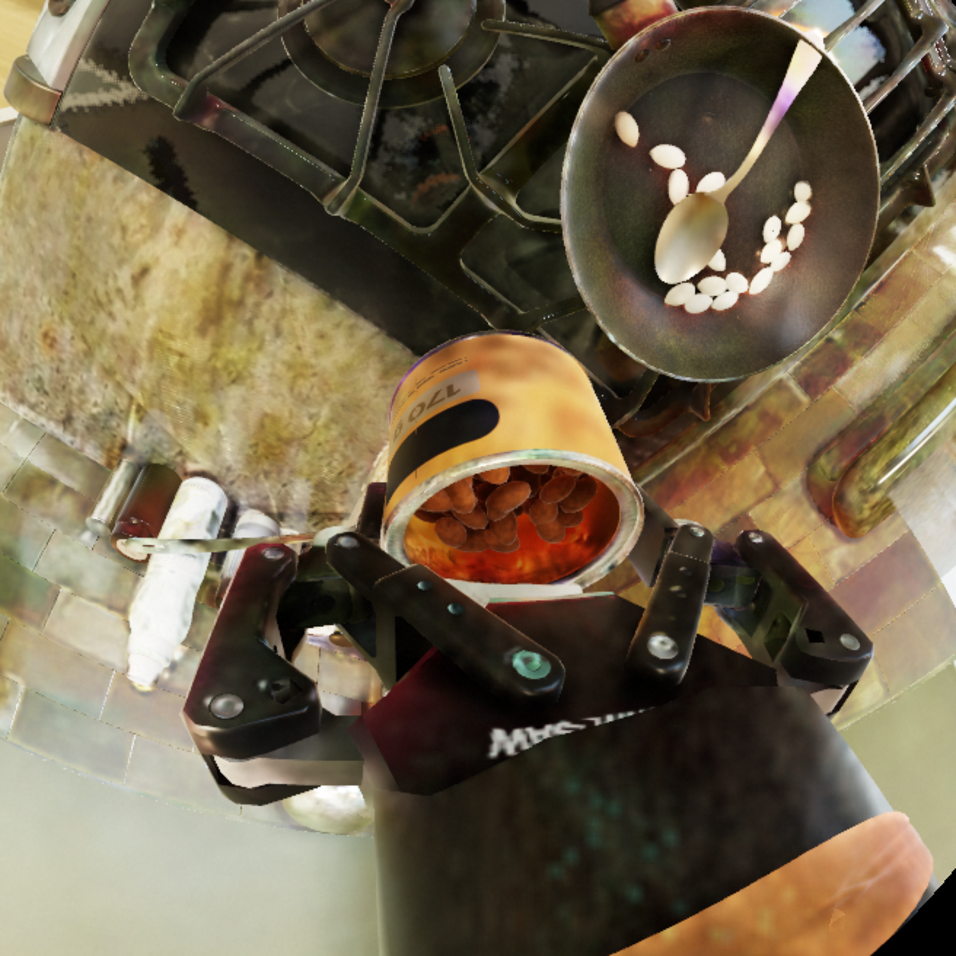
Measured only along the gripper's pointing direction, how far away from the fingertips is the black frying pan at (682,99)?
5.6cm
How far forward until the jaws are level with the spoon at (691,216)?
7.3cm
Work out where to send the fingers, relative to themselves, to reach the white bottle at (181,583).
22.5cm left, 15.0cm down, 13.1cm forward
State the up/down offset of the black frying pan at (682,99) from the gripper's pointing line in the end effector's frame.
18.0cm up
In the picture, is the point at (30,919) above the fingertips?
no
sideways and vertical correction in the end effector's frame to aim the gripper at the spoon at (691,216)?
11.5cm right, 12.0cm up
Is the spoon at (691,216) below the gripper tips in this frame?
no
